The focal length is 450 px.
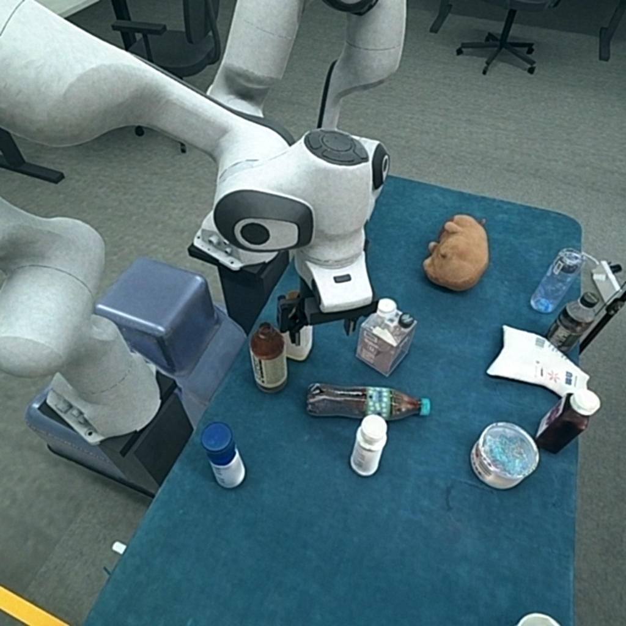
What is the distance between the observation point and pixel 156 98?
48.7cm

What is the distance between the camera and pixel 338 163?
455mm

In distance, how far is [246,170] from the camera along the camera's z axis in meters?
0.488

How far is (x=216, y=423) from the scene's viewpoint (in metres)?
0.709

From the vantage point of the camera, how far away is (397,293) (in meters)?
1.114

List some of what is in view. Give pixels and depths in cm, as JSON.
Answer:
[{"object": "cola bottle", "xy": [345, 396], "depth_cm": 87.1}, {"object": "brown plush toy", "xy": [458, 243], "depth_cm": 102.0}, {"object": "white bag", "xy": [554, 373], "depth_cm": 93.3}, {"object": "dark bottle", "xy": [576, 322], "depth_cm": 91.3}, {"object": "brown bottle", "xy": [266, 375], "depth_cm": 87.9}, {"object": "clear box", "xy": [378, 332], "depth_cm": 90.0}]

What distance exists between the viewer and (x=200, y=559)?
74.9 cm

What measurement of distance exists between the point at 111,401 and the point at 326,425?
39.7cm

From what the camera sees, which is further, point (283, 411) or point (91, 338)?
point (283, 411)

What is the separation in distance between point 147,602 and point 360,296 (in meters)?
0.593

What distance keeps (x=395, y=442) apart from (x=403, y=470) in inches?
2.13

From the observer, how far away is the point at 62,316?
1.903 feet

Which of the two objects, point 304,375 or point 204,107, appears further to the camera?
point 304,375

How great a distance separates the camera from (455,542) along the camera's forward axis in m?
0.769

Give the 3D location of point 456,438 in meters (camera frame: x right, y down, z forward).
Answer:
(0.279, 0.244, 0.884)

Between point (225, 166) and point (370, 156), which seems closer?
point (225, 166)

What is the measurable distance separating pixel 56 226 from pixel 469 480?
2.614 ft

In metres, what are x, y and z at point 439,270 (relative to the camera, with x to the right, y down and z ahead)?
(0.295, -0.099, 1.061)
